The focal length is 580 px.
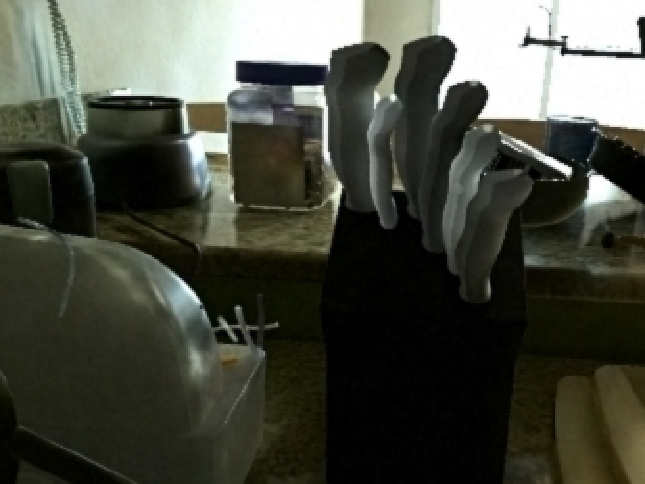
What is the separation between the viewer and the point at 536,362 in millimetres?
595

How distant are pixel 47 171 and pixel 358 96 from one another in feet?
0.958

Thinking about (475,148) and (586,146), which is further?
(586,146)

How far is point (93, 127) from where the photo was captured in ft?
2.458

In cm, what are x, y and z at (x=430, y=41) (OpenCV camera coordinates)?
(6.1, -11.2, 31.8)

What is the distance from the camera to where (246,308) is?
66.0cm

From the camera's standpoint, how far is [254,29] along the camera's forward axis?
5.805ft

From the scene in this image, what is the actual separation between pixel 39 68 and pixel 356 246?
2.279ft

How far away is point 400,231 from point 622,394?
262 mm

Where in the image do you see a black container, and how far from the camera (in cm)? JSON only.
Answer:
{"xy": [619, 169], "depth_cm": 64.3}

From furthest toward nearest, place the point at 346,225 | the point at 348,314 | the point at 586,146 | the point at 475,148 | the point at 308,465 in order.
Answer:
1. the point at 586,146
2. the point at 308,465
3. the point at 346,225
4. the point at 348,314
5. the point at 475,148

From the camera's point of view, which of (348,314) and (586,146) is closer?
(348,314)

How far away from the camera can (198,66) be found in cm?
141.1

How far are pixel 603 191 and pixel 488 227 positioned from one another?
0.653 m

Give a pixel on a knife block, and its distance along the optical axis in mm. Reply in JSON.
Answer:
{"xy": [440, 348], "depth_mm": 385}

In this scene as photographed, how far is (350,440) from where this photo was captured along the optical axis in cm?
43.0

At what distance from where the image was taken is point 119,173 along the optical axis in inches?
28.64

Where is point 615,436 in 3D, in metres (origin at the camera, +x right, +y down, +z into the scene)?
(0.228, 0.152, 0.425)

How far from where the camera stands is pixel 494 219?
0.295 meters
